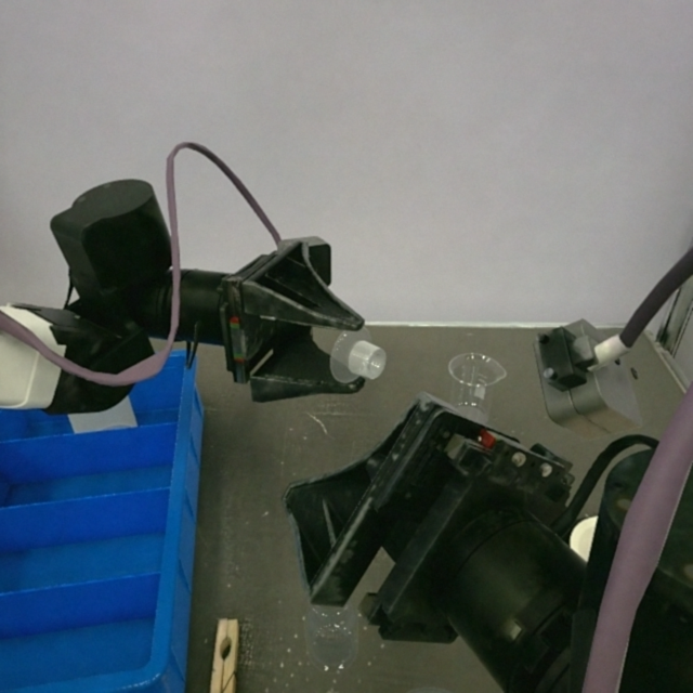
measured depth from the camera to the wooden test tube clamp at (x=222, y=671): 43 centimetres
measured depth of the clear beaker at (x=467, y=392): 62 centimetres
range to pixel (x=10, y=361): 35 centimetres
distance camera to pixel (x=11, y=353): 35 centimetres
